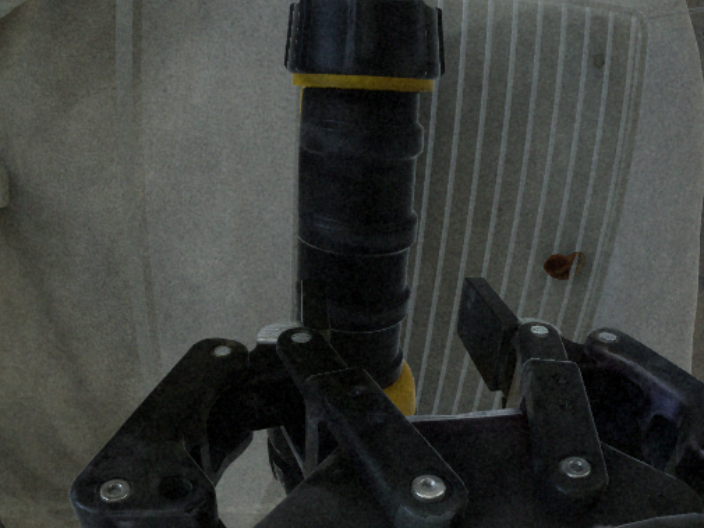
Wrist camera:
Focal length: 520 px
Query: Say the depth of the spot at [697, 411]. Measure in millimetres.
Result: 92 mm
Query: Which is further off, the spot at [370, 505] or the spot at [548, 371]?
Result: the spot at [548, 371]
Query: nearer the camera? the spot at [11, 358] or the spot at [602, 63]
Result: the spot at [602, 63]
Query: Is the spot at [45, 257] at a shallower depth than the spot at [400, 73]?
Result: nope
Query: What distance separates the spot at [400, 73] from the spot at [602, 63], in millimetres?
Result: 93 mm
